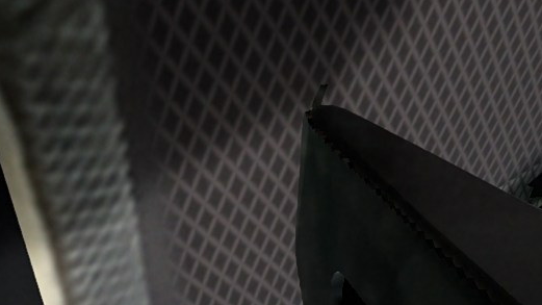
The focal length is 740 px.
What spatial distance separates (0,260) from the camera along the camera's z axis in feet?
0.29

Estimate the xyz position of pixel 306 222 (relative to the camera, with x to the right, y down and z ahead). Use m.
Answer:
(0.003, 0.007, 0.074)

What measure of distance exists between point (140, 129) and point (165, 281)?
0.03 meters

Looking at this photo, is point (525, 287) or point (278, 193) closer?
point (525, 287)

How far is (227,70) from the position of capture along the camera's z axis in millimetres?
94

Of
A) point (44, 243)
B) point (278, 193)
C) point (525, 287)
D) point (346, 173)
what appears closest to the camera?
point (525, 287)

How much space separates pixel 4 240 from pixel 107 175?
0.048ft

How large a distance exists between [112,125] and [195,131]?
0.045 feet

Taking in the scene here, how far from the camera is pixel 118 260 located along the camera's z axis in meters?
0.10

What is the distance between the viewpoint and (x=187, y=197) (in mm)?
102

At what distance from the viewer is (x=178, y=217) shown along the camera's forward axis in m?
0.10

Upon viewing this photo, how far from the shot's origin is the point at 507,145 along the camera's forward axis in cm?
15.4

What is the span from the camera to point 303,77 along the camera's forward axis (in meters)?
0.10

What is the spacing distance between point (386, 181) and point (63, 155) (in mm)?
44

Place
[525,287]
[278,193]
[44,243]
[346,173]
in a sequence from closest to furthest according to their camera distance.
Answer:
[525,287]
[346,173]
[44,243]
[278,193]

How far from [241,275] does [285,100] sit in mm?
32

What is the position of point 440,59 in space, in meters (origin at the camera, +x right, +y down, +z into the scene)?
(0.027, -0.015, 0.124)

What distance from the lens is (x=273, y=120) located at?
0.345 feet

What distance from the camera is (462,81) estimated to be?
0.431 feet

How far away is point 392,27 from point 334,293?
0.06 meters

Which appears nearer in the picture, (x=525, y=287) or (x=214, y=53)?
(x=525, y=287)

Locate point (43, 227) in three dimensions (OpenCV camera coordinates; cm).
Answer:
(-2.7, 0.9, 8.5)
